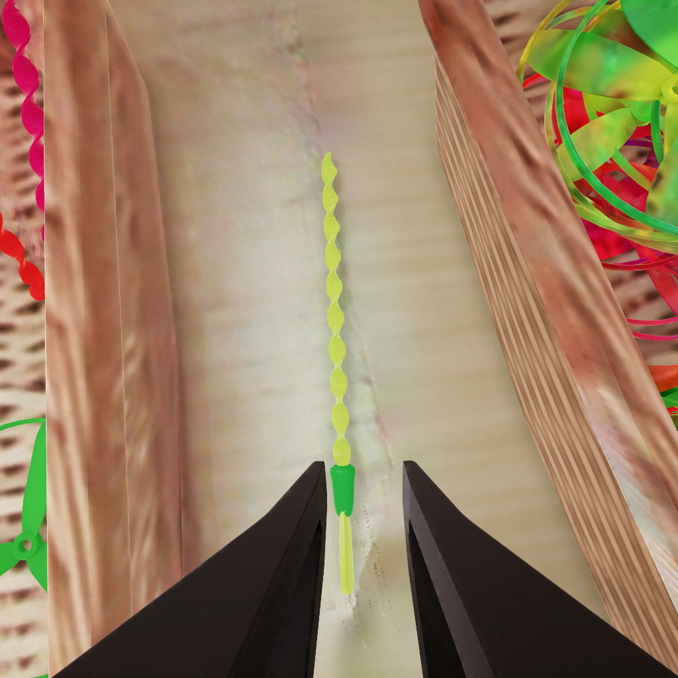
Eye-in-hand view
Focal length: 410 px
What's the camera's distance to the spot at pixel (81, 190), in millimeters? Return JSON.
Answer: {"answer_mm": 147}
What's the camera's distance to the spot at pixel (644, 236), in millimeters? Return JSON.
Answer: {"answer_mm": 162}
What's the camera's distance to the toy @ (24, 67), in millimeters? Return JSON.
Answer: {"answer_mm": 187}
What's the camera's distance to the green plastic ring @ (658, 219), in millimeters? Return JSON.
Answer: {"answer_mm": 157}
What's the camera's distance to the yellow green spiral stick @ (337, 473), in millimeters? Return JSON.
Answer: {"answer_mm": 216}
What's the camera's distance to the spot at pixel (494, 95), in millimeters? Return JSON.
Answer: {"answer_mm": 157}
